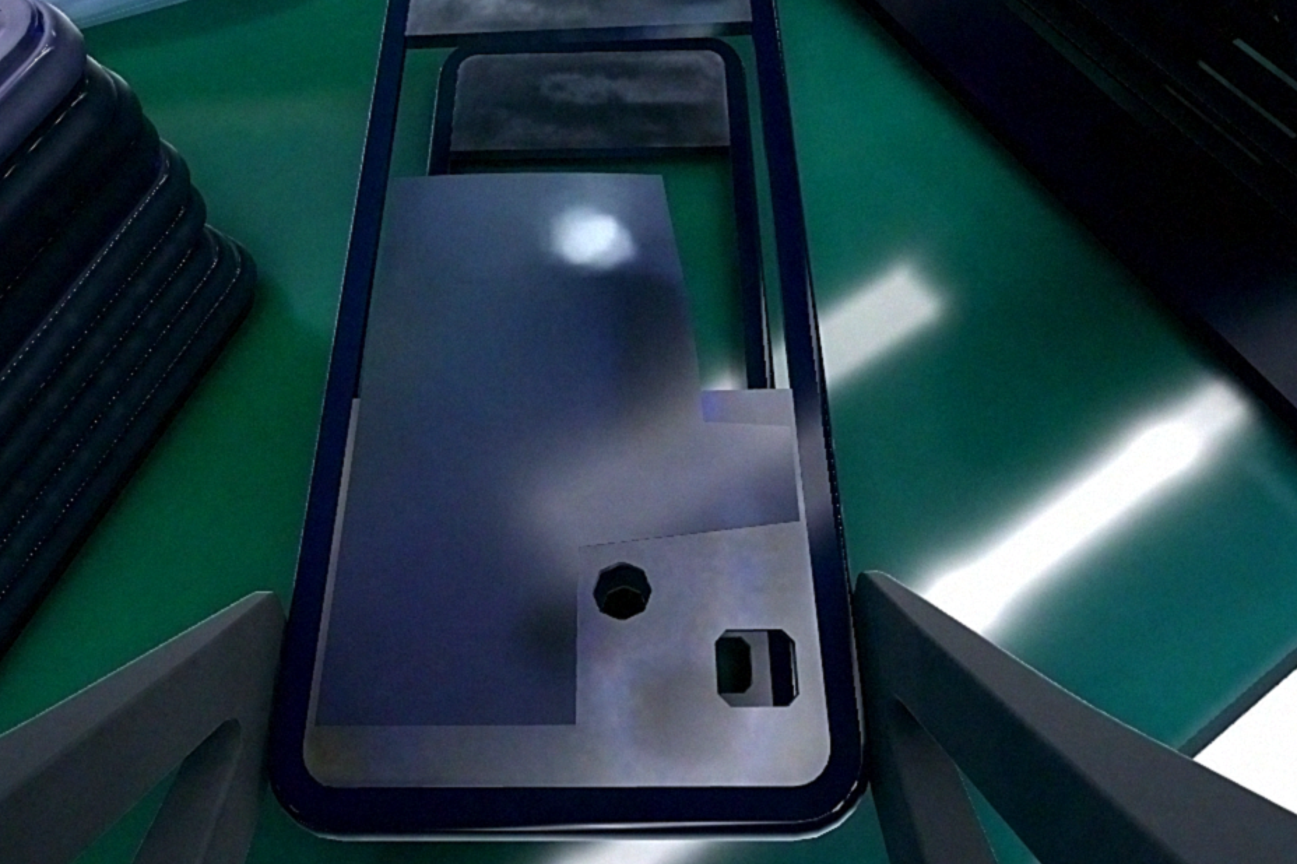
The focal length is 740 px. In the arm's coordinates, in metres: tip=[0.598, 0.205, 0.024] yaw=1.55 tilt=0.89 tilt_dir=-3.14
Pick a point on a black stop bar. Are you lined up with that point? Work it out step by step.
Black stop bar: at (1271, 340)
Going straight down, the gripper lands at: (583, 639)
Error right in the picture ≈ 0.128 m
Error up in the picture ≈ 0.054 m
Picture right, in the arm's axes = (cos(yaw), sin(yaw)) = (cos(1.55), sin(1.55)) = (0.021, 1.000)
Picture up, in the arm's axes = (-sin(yaw), cos(yaw)) = (-1.000, 0.021)
Move = error right × picture right + error up × picture up = 0.128 × (0.021, 1.000) + 0.054 × (-1.000, 0.021) = (-0.051, 0.129) m
Goal = tip + move = (0.598, 0.205) + (-0.051, 0.129) = (0.547, 0.334) m
Length of the move = √((-0.051)² + 0.129²) = 0.139 m
Lined up (within 0.02 m)? 0.139 ≥ 0.02, so no
